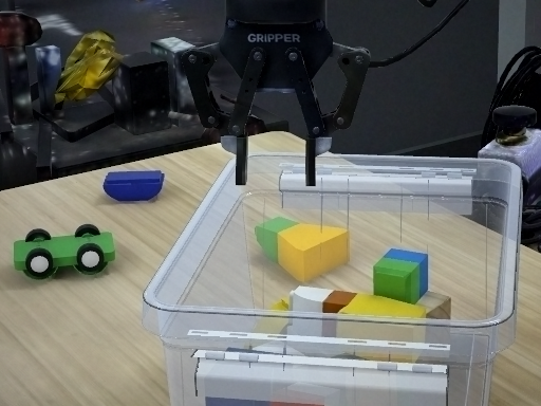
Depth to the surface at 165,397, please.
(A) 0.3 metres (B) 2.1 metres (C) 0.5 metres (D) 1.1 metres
D

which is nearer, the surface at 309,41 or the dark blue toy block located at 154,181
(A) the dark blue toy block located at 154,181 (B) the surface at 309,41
B

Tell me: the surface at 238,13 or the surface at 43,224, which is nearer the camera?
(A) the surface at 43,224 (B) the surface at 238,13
B

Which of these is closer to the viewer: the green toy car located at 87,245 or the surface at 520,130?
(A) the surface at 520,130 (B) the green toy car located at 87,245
B

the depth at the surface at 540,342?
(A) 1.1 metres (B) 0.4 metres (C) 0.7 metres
A

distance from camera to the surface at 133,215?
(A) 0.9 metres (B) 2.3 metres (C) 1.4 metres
C

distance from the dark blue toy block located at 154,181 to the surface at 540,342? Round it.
0.5 metres

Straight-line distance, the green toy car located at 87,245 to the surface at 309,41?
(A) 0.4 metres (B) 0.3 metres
A

